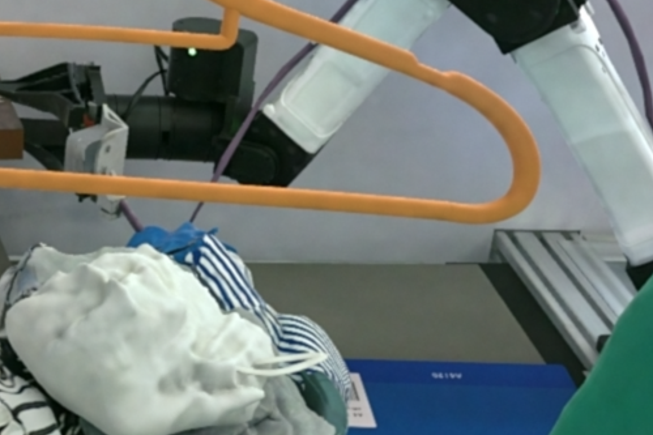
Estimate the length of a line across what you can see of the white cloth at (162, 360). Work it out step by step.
Physical size ≈ 15.5 cm
Edge pixels: (42, 287), (253, 416)
Size in pixels = √((253 - 42)² + (416 - 287)²) = 247 px
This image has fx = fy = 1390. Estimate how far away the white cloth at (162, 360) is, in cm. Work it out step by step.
Depth = focal length · physical size / size in pixels = 1390 · 15.5 / 247 = 87.2 cm
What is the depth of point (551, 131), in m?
1.371
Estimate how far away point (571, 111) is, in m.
1.056
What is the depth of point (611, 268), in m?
1.357
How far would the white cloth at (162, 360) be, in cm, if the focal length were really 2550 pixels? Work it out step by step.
Depth = focal length · physical size / size in pixels = 2550 · 15.5 / 247 = 160.0 cm
